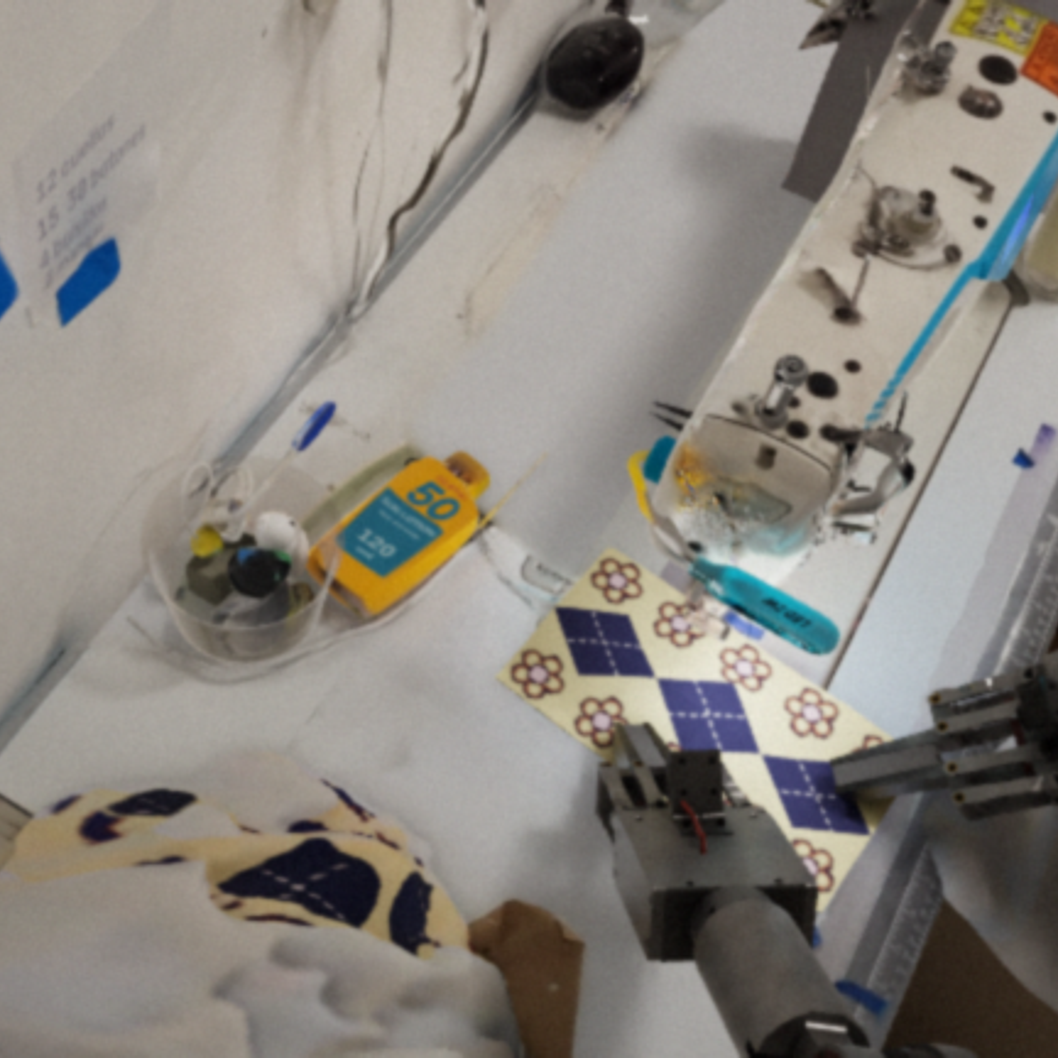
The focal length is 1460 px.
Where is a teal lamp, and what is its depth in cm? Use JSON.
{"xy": [733, 591], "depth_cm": 81.5}
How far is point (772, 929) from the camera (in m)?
0.648
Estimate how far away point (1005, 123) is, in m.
0.910
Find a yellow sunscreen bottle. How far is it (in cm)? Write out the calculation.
Pixel: (375, 532)
Edge pixels: (375, 492), (438, 567)
Apparent span = √((438 − 375)² + (567 − 492)²) = 98 px
True span ≈ 6.5 cm
Depth = focal length × true span / apparent span = 1460 × 6.5 / 98 = 96.8 cm
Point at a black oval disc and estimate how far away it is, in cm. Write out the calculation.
Pixel: (584, 86)
Edge pixels: (556, 102), (634, 24)
Apparent span = √((634 − 556)² + (102 − 24)²) = 110 px
True span ≈ 8.8 cm
Depth = focal length × true span / apparent span = 1460 × 8.8 / 110 = 116.8 cm
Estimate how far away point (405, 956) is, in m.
0.784
